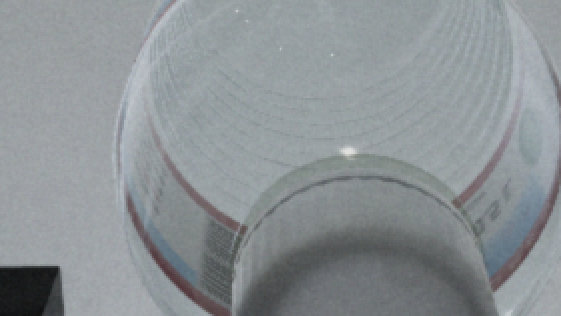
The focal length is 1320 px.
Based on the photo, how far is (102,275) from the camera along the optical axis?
0.39 metres

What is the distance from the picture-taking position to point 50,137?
355 mm

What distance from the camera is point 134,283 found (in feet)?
1.28

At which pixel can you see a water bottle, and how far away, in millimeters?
(254, 45), 158 millimeters

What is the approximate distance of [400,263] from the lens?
0.437ft

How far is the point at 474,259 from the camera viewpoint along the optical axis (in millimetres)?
137

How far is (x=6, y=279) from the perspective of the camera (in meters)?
0.14

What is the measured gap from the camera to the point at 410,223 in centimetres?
13.4

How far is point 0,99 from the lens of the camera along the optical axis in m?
0.34
